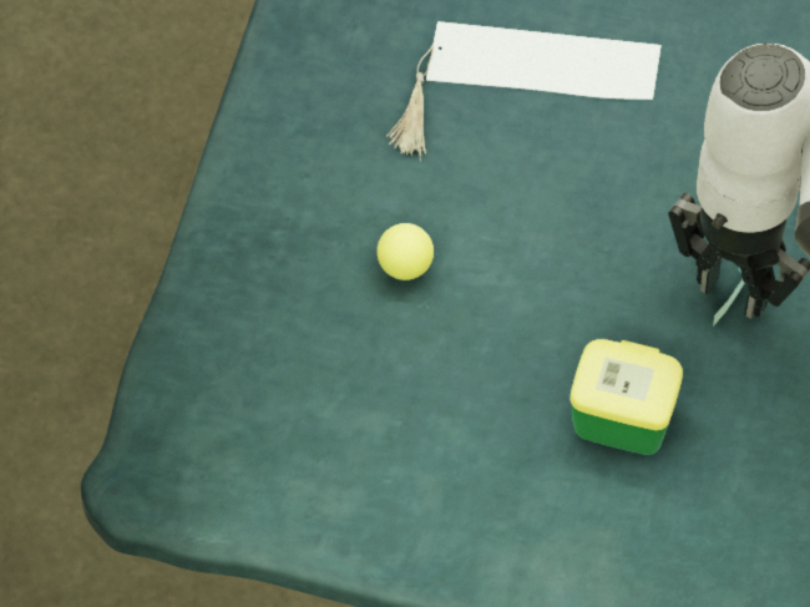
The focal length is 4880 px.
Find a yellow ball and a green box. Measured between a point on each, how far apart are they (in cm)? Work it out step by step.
Yellow ball: pixel (410, 248), depth ≈ 432.0 cm
Green box: pixel (623, 399), depth ≈ 422.3 cm
Difference across the image ≈ 22.8 cm
Depth difference = 432.0 - 422.3 = 9.7 cm
Distance = sqrt(difference across the image^2 + depth difference^2) = sqrt(22.8^2 + 9.7^2) = 24.8 cm
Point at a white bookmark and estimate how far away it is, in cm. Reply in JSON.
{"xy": [471, 64], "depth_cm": 449.4}
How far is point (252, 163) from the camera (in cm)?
441.8
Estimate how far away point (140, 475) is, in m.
4.23
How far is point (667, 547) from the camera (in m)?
4.22
